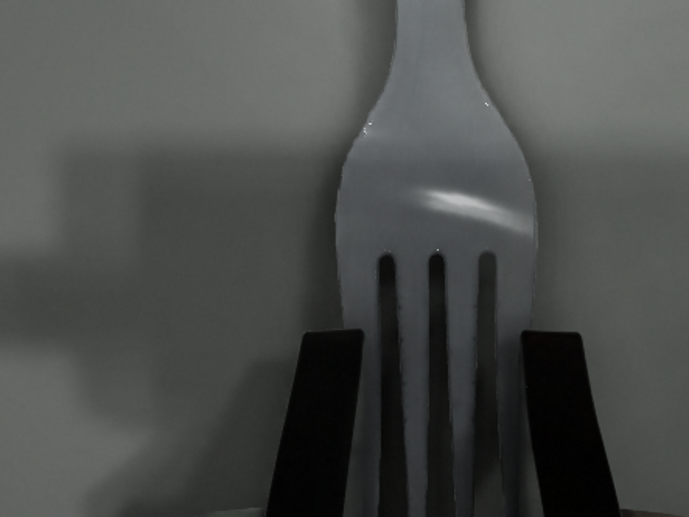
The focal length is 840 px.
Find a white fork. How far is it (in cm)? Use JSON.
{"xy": [420, 176], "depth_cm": 10.8}
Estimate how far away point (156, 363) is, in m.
0.12
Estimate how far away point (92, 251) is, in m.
0.12
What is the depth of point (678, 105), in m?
0.12
